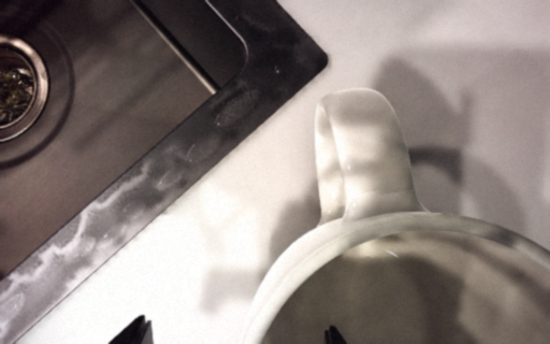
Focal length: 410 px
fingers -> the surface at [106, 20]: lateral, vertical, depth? You'd move 6.5 inches left, 2.2 inches up and 13.9 inches forward.
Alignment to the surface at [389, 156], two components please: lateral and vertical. Move the gripper 1.5 inches right and 1.8 inches up.
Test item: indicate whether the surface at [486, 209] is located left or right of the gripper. Right.
